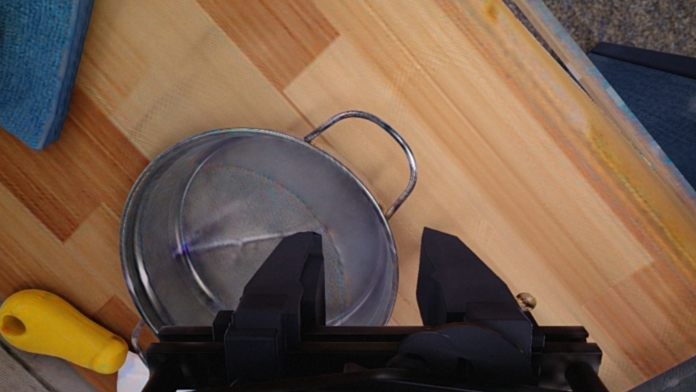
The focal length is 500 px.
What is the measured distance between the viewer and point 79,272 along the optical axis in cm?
22.1

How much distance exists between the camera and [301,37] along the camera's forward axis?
0.172 m

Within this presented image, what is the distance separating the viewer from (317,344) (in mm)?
110

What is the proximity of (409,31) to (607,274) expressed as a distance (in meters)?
0.112

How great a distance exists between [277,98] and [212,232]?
62mm

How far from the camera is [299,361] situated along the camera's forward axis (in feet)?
0.355

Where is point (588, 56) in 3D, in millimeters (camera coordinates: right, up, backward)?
(307, 178, -625)

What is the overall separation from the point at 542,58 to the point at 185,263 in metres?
0.156

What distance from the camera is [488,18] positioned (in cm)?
16.0

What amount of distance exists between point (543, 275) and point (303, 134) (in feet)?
0.337

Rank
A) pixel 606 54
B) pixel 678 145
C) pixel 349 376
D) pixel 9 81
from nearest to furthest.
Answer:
pixel 349 376, pixel 9 81, pixel 678 145, pixel 606 54

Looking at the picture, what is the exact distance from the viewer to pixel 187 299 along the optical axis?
0.202 m

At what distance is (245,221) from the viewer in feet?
0.648

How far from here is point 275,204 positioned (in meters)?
0.193

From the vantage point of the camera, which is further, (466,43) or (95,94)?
(95,94)

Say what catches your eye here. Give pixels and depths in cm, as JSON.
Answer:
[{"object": "toy knife", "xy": [64, 338], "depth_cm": 21.5}]

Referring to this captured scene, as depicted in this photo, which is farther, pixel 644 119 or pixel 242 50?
pixel 644 119

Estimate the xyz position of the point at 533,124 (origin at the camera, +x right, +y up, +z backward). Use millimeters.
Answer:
(63, 24, -167)
